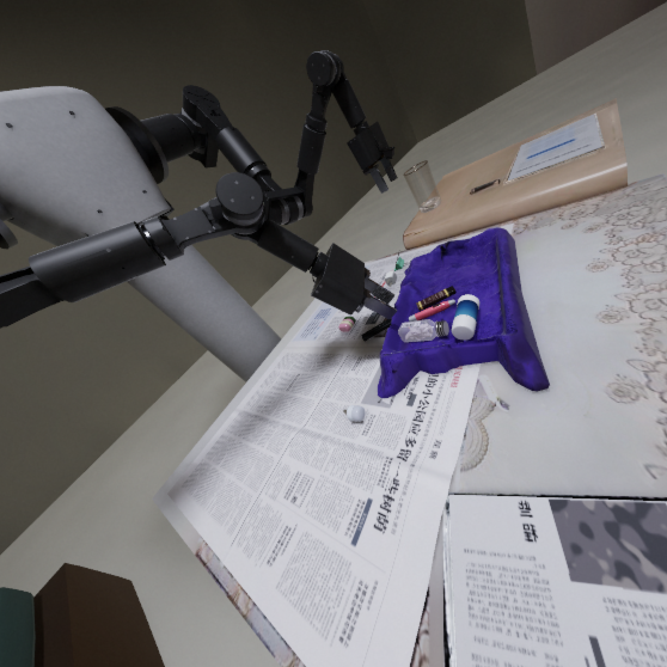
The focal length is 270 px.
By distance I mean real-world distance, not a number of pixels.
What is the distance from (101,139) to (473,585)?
3.169 feet

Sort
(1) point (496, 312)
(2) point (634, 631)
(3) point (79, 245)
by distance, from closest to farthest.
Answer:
(2) point (634, 631) < (3) point (79, 245) < (1) point (496, 312)

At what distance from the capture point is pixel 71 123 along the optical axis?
60.1 cm

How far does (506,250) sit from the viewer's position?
46.0 centimetres

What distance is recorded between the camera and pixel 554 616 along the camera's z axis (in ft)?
0.629

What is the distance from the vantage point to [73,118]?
604 millimetres

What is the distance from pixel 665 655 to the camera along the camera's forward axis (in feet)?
0.499

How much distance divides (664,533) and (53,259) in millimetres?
605

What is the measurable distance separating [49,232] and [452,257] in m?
0.864

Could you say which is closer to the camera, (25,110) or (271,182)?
(25,110)

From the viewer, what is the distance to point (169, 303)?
761 mm

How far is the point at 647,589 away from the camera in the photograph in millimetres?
169

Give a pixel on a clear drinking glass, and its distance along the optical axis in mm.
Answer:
(416, 177), 746 mm

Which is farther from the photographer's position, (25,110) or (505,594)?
(25,110)

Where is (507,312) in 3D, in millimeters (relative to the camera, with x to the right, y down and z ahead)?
(263, -36, 356)

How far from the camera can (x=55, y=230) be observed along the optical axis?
24.82 inches

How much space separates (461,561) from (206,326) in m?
0.749

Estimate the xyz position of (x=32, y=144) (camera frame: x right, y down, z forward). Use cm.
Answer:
(-53.5, -36.2, 56.7)
